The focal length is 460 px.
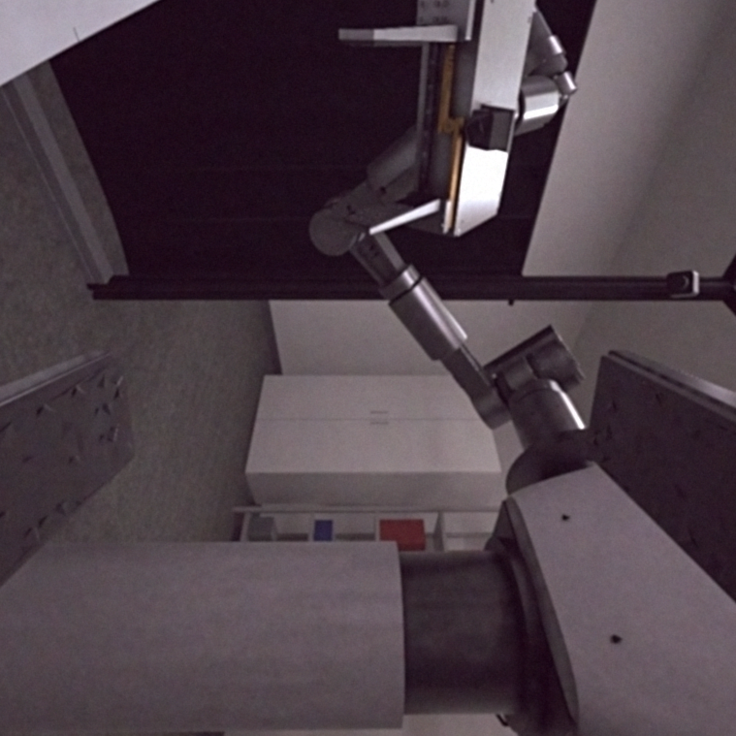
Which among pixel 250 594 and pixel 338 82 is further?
pixel 338 82

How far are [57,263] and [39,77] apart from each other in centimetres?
47.8

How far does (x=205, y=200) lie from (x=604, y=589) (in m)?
1.478

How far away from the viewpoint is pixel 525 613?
1.270ft

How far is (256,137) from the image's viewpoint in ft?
4.285

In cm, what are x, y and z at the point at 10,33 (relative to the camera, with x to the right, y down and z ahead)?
(-20.7, -19.3, 26.6)

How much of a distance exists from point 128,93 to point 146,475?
1.311 meters

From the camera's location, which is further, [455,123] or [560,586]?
[560,586]

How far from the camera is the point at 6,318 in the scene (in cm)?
109.6

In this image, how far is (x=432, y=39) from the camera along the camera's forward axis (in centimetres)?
27.8

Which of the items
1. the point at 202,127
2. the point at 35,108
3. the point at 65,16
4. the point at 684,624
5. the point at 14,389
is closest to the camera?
the point at 14,389

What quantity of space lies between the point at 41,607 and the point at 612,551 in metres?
0.500

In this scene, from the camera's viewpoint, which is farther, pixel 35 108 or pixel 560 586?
pixel 35 108

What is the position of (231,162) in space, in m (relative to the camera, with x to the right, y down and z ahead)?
(-0.404, -0.608, 1.357)

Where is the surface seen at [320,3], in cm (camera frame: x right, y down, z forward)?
(-11.3, -86.7, 109.2)

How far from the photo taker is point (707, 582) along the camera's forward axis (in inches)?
15.27

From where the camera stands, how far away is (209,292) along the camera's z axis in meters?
1.450

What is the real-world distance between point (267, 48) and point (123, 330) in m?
1.023

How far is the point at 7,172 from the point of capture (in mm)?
1099

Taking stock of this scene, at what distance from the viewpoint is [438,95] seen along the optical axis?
1.095ft

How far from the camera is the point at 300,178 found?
1.406 m

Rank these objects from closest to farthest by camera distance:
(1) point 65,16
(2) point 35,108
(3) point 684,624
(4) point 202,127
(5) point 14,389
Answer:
(5) point 14,389
(1) point 65,16
(3) point 684,624
(2) point 35,108
(4) point 202,127

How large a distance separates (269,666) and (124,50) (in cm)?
146.3
